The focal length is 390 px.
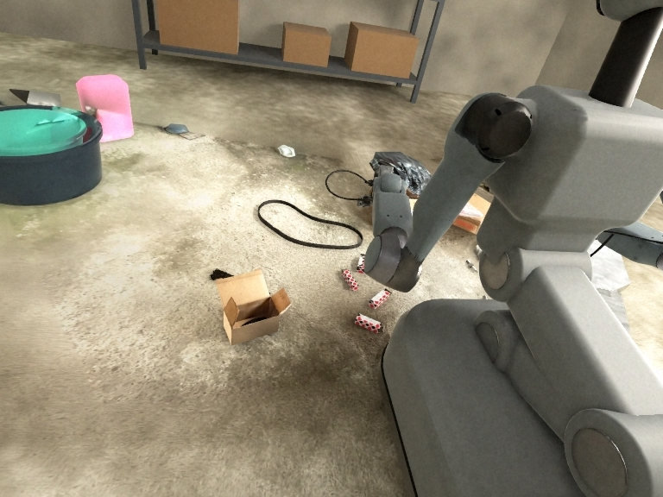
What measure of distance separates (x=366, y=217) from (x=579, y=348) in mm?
1196

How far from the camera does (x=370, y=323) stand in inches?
50.05

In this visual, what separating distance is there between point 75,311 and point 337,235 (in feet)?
3.143

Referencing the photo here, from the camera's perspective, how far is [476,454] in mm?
719

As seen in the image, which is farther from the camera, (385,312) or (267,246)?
(267,246)

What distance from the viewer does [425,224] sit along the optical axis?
2.596ft

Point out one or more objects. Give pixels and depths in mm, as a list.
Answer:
- pink flat panel (97, 90): 1817 mm
- black rubber belt (283, 235): 1584 mm
- small brown cardboard box (237, 290): 1187 mm

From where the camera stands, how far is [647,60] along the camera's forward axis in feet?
2.232

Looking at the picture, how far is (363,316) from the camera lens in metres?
1.290

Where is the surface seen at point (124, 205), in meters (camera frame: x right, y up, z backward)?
(-0.832, 0.172, -1.586)

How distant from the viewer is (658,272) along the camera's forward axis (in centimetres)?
185.8

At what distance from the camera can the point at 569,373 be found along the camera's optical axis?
2.288ft

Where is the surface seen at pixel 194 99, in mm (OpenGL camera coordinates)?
(-911, 991, -2624)

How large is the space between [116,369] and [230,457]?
0.387 meters

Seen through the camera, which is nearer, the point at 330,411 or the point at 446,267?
the point at 330,411

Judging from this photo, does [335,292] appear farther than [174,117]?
No

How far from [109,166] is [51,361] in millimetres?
1065

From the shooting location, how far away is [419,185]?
1.739 m
